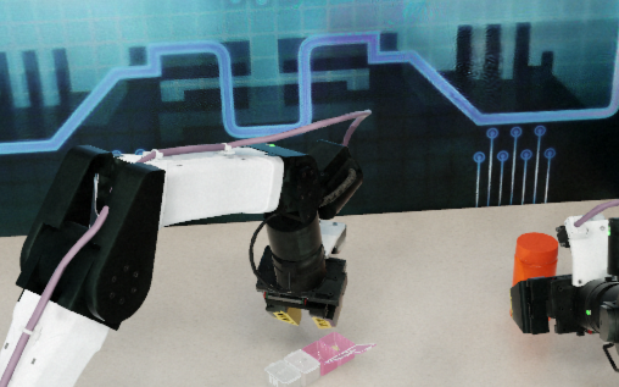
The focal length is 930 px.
| depth of the surface at [570, 210] | 1465 mm |
| the surface at [122, 282] distance from the plastic pill container @ [321, 355] | 458 mm |
| depth of the surface at [135, 123] | 1375 mm |
| the plastic pill container @ [321, 355] vs the surface at [122, 282] depth delta | 410 mm |
